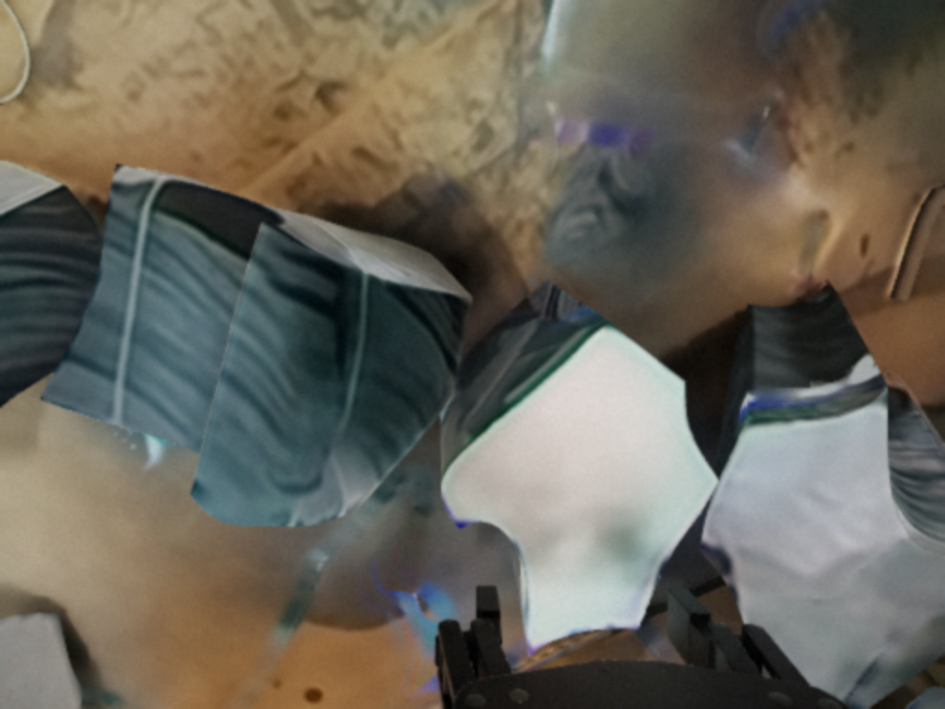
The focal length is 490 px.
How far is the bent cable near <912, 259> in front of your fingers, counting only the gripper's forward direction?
Around 7.2 centimeters
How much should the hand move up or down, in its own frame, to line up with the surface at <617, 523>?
Up 2.6 centimeters
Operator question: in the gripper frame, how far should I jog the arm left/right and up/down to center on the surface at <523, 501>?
Left 2.0 centimeters / up 3.6 centimeters
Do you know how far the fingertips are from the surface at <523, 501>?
Around 4.5 centimeters
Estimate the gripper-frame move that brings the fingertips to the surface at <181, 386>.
Left 15.5 centimeters / up 8.2 centimeters / forward 1.3 centimeters
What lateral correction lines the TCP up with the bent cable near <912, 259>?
Right 19.1 centimeters
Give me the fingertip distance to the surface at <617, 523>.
Around 3.8 centimeters
